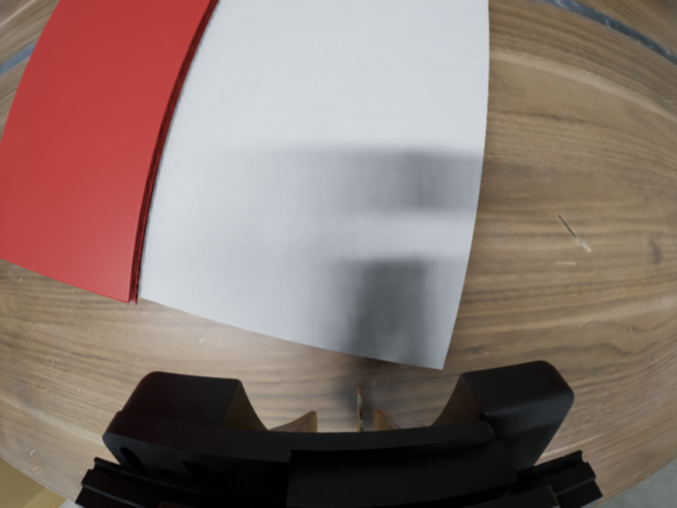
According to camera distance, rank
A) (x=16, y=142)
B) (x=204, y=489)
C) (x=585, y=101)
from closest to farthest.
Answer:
(x=204, y=489)
(x=16, y=142)
(x=585, y=101)

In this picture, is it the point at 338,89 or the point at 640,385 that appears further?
the point at 640,385

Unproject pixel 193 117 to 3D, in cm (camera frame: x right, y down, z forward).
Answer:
(-6.8, -6.4, 13.0)

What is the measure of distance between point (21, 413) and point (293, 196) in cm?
34.7

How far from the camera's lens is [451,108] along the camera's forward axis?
0.424 feet

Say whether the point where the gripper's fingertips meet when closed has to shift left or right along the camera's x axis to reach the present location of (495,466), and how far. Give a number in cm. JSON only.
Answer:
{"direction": "right", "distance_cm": 1.7}

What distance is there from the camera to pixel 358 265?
0.132m

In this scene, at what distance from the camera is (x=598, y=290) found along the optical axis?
0.553 ft

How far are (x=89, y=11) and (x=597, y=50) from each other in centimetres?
38.0

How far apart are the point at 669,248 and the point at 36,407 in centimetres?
57.8

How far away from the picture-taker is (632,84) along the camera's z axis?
16.4 centimetres

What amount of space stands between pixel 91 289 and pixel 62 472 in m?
0.249

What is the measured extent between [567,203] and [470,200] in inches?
3.82

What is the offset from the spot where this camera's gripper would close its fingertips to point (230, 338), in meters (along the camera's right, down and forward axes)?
(-0.065, -0.035, 0.023)

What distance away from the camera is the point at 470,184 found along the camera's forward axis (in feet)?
0.428

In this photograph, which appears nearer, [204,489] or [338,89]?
[204,489]

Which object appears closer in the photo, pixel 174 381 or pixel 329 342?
pixel 174 381

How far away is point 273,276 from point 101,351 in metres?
0.152

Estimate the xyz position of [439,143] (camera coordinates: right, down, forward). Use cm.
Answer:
(4.4, -4.9, 13.0)

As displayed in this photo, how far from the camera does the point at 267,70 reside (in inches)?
5.10

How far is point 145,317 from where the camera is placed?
0.169 metres

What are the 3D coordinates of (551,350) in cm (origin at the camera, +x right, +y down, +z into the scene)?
(13.9, 6.3, 17.0)

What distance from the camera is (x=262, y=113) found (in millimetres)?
130

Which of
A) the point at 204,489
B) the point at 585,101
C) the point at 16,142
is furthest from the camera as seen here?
the point at 585,101

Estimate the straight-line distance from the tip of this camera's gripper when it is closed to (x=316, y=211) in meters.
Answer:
0.102

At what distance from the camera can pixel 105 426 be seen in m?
0.172

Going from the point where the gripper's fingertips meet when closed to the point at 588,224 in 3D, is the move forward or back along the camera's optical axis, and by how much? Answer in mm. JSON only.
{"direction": "forward", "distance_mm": 20}
